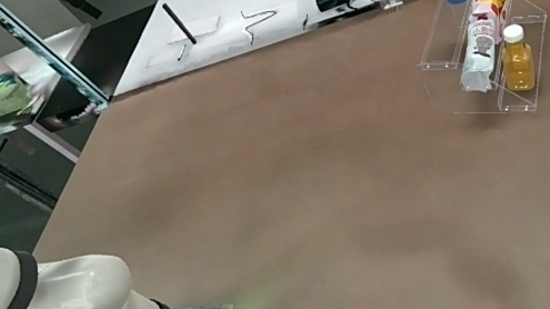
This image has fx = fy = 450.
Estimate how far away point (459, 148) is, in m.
1.03
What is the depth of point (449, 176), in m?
0.99
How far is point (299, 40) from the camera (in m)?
1.57
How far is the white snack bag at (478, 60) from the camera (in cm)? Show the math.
True span: about 15.8 cm
Endpoints: (475, 89), (483, 20)
Span in pixels = sqrt((483 - 475)^2 + (89 - 20)^2) = 69 px
Depth = focal length * true span / span in pixels = 450 * 15.8 / 69 = 103.0 cm
